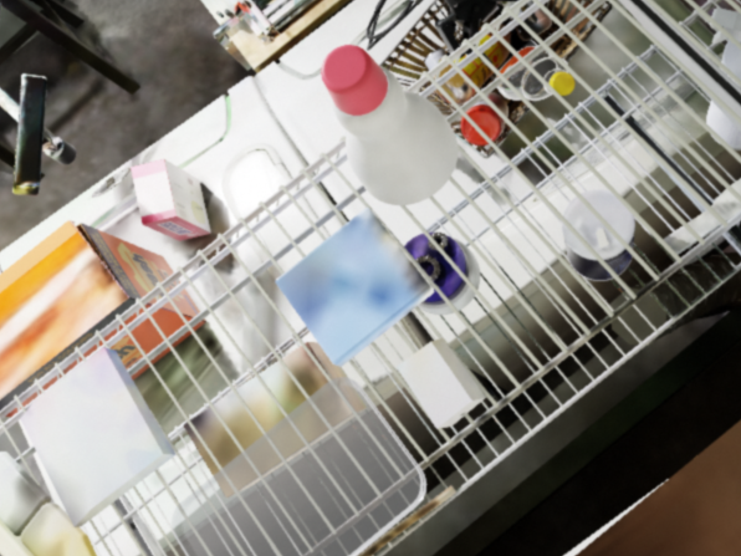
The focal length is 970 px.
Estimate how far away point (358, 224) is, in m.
0.902
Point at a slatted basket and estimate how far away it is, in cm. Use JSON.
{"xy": [424, 54], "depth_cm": 169.2}
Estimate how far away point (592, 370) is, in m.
2.363
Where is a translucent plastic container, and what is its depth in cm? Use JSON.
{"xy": [294, 528], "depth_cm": 86.3}
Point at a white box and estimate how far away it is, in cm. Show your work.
Position in the image: (76, 418)
Opposite edges: (60, 379), (126, 492)
Apparent span = √((126 − 60)² + (492 − 379)²) = 131 px
Actual span ≈ 12.4 cm
Distance = focal length × actual span ÷ apparent span = 970 × 12.4 ÷ 131 = 91.8 cm
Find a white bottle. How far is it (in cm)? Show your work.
Position in the image: (404, 144)
Opposite edges: (345, 147), (422, 96)
Apparent span = √((422 − 345)² + (147 − 96)²) = 92 px
Actual span ≈ 8.2 cm
Distance = focal length × actual span ÷ apparent span = 970 × 8.2 ÷ 92 = 86.5 cm
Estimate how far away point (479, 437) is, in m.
2.418
